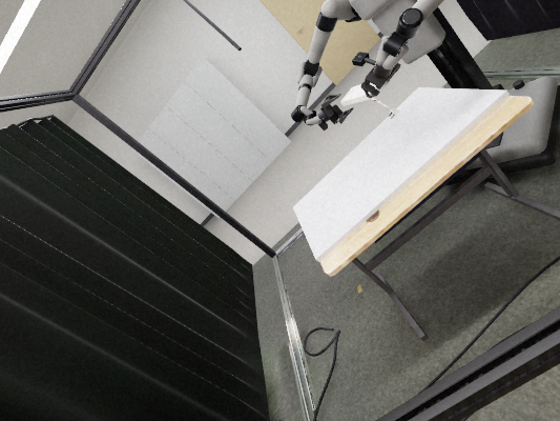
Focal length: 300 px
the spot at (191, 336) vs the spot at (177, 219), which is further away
The spot at (177, 219).
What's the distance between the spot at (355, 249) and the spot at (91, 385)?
Around 1.05 meters.
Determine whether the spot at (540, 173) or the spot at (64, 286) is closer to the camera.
The spot at (64, 286).
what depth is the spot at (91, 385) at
Around 1.01 meters.
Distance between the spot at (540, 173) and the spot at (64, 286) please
Around 2.14 meters.
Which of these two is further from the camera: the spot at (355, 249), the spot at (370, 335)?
The spot at (370, 335).
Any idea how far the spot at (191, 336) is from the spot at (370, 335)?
Around 0.92 meters.
